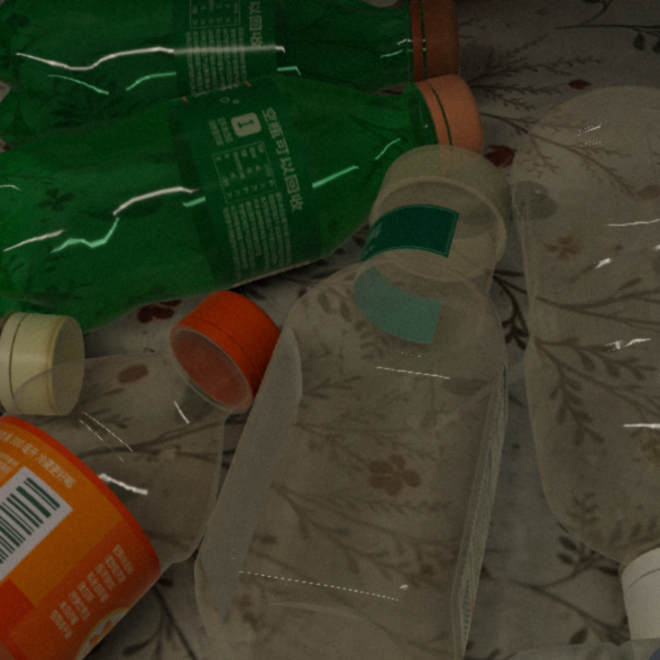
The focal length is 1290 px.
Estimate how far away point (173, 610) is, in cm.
34.4
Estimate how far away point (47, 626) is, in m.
0.296
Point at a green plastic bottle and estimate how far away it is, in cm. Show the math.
Pixel: (265, 191)
Edges: (175, 99), (233, 287)
Size in pixels = √((233 - 175)² + (287 - 99)²) = 197 px
Physical size ≈ 6.0 cm
Depth = focal length · physical size / size in pixels = 1290 · 6.0 / 197 = 39.3 cm
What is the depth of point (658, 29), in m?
0.480
